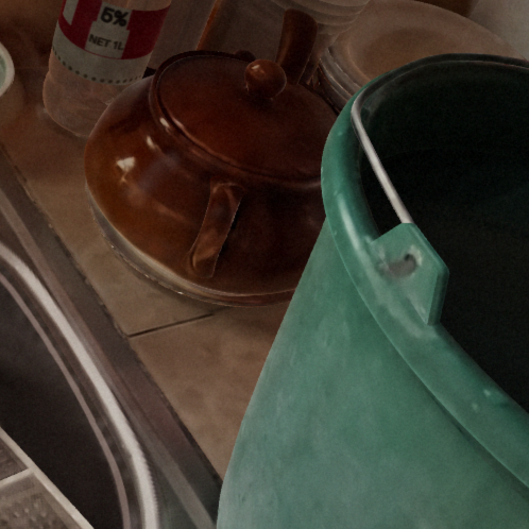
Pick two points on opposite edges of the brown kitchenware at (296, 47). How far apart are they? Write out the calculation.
Real span ≈ 2.7 cm
Edge pixels: (278, 44), (312, 50)
Apparent span = sqrt((312 - 278)^2 + (50 - 44)^2) = 35 px
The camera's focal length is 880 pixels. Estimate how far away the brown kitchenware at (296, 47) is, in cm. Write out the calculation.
Distance from the camera = focal length * real span / apparent span = 880 * 2.7 / 35 = 67.9 cm
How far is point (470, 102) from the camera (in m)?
0.43
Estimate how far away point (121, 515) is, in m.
0.52
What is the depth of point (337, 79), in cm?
77.6
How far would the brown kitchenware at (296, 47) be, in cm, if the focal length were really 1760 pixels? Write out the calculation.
Distance from the camera = focal length * real span / apparent span = 1760 * 2.7 / 35 = 135.8 cm
